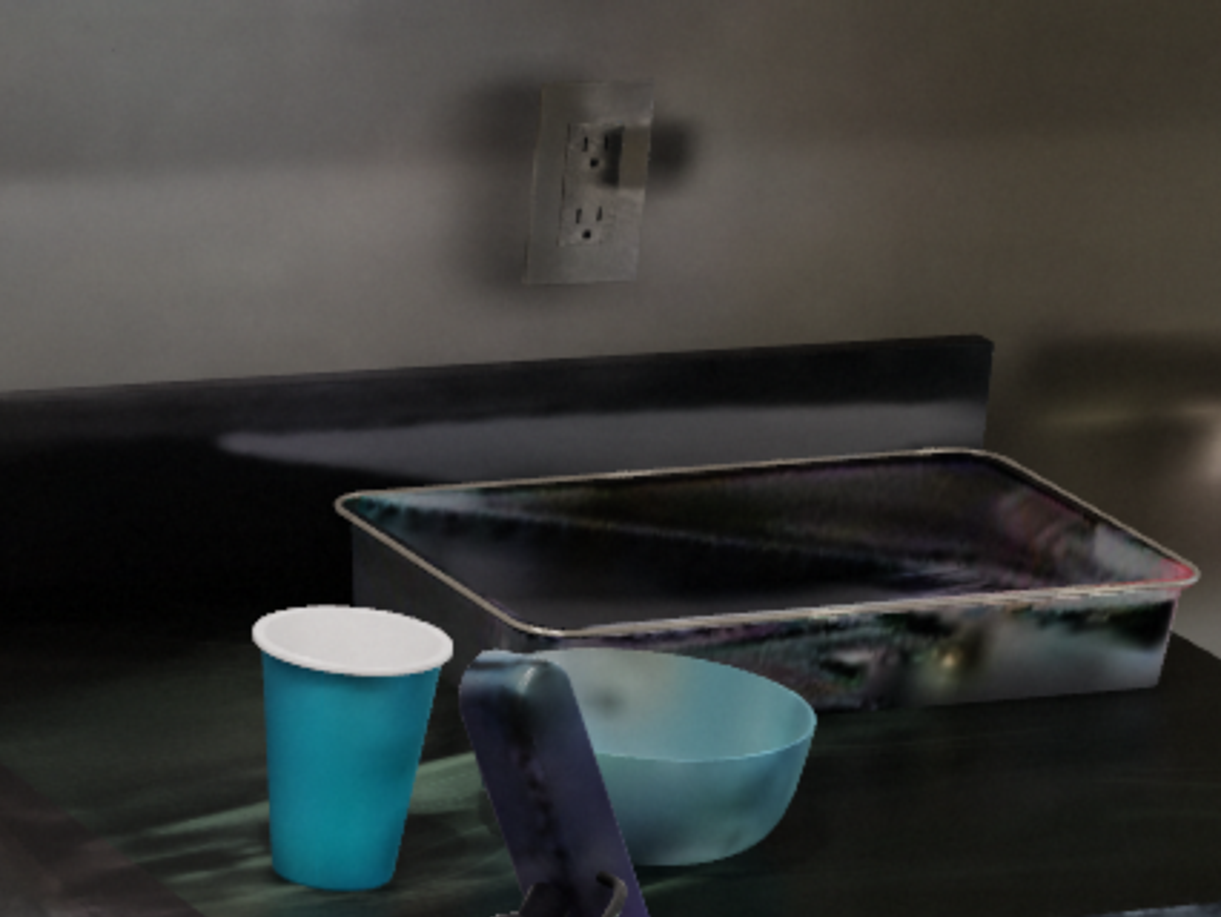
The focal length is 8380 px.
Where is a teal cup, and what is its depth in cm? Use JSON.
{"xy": [345, 709], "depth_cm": 395.6}
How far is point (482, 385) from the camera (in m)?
4.512
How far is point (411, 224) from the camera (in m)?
4.478
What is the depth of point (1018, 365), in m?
4.710
